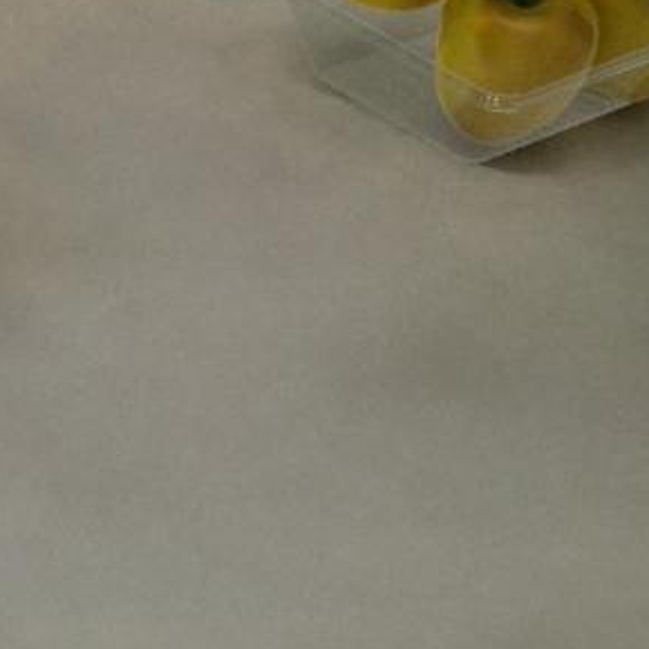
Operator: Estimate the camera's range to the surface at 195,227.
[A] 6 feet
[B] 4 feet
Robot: A
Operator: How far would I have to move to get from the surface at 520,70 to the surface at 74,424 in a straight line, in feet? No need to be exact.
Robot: 1 foot
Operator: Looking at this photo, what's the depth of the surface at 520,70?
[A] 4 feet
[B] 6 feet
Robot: B
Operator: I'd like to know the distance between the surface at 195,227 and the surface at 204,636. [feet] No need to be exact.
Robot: 1 foot
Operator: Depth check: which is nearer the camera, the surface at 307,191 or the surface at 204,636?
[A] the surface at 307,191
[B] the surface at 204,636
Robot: B
